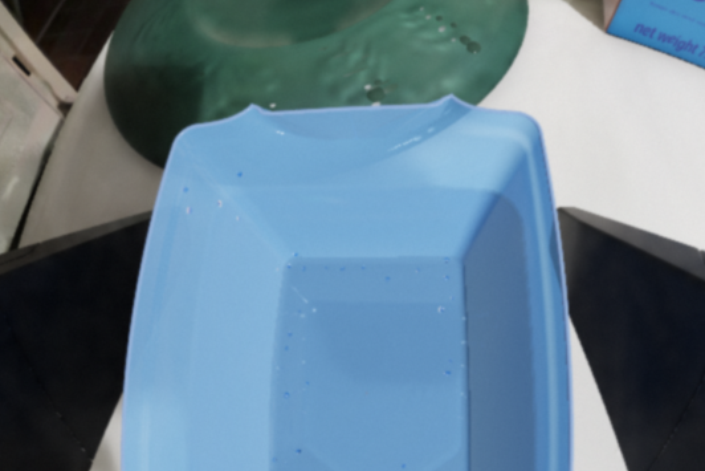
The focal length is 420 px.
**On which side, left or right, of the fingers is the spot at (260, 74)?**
Left.

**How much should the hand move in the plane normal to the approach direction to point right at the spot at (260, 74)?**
Left: 54 mm, up: 27 mm.

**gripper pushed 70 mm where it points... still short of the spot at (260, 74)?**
Yes.

